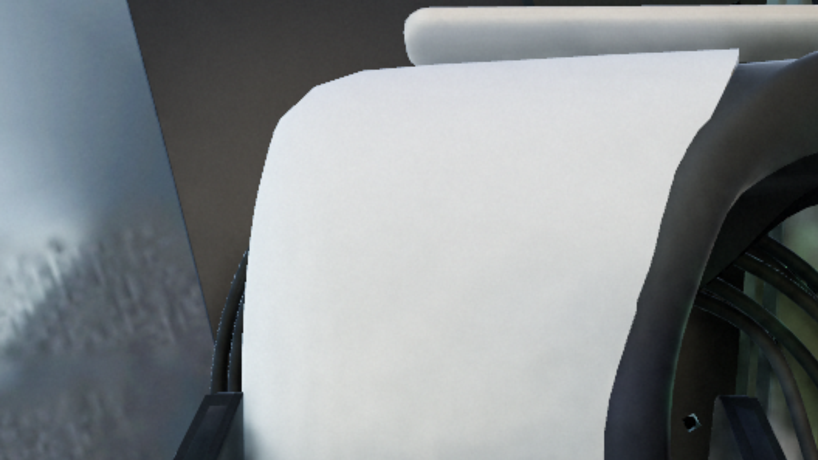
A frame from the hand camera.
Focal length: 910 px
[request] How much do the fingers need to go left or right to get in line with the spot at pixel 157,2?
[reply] It comes to 0.114 metres to the left.
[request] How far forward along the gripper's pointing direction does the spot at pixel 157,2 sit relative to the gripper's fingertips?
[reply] Estimated 0.167 metres.
